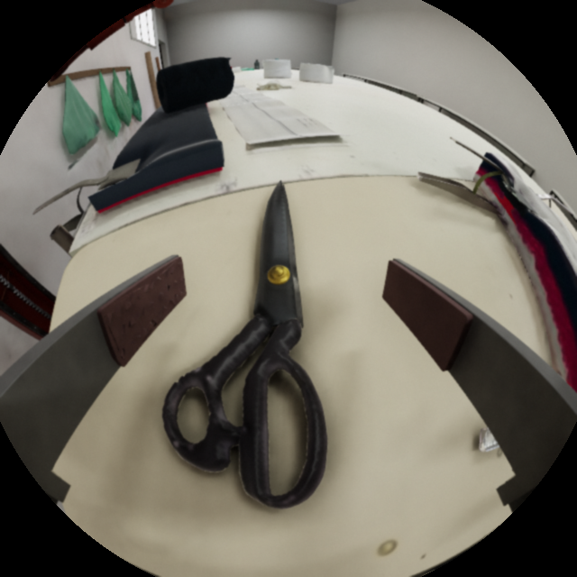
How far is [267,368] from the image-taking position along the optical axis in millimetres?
95

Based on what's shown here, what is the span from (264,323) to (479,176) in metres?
0.433

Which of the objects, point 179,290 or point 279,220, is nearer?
point 179,290

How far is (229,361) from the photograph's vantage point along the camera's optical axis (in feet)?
0.318

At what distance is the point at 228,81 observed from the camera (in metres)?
0.333

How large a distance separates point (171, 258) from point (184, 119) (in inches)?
15.90

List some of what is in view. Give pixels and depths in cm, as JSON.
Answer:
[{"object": "dark fabric strip", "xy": [164, 157], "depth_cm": 17.4}, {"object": "white roll", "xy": [323, 70], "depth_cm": 79.3}, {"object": "dark fabric roll", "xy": [175, 81], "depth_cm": 26.6}, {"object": "white pattern strip", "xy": [271, 119], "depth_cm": 33.3}, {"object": "metal clamp", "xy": [113, 176], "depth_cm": 19.8}]

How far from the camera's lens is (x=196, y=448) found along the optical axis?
0.073m

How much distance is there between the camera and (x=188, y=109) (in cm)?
35.7

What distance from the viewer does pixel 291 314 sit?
0.364ft

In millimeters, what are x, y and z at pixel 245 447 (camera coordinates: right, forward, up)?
(-18, 74, -67)

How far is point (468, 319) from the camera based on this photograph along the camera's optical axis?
0.143 ft

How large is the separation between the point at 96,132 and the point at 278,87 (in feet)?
4.623

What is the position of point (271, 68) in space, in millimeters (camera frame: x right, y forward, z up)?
(-112, 941, 1480)

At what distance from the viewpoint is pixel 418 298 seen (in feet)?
0.223

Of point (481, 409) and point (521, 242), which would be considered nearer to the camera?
point (481, 409)

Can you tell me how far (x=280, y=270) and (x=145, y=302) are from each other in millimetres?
72

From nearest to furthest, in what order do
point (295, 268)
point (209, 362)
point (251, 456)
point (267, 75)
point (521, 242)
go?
1. point (251, 456)
2. point (209, 362)
3. point (295, 268)
4. point (521, 242)
5. point (267, 75)
